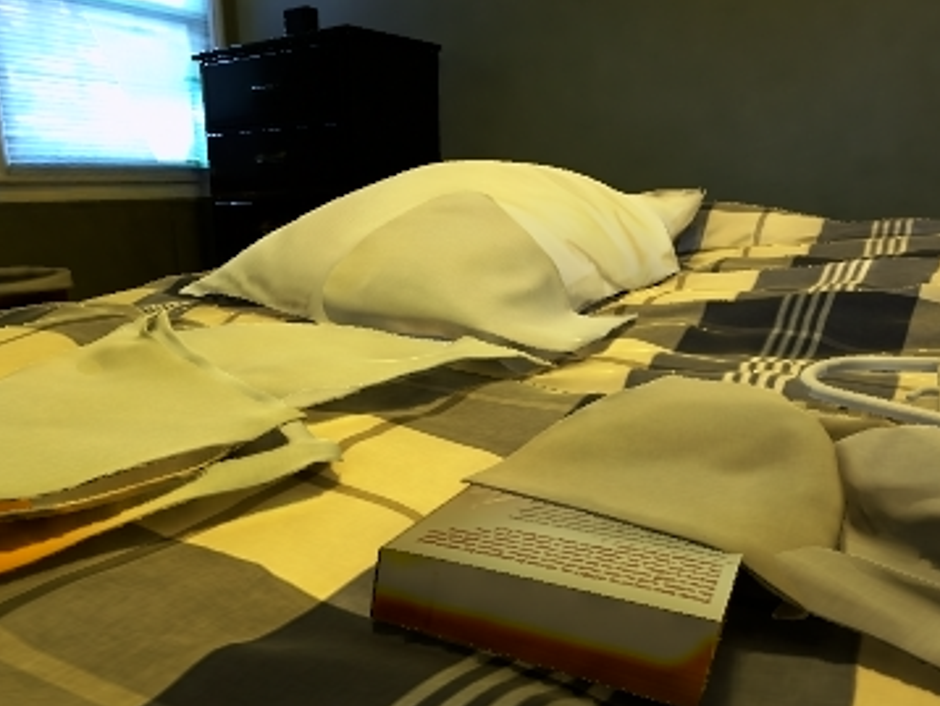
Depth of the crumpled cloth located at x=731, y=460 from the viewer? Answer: 30.2 cm
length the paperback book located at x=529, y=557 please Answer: 10.4 cm
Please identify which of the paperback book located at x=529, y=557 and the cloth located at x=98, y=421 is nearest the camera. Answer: The paperback book
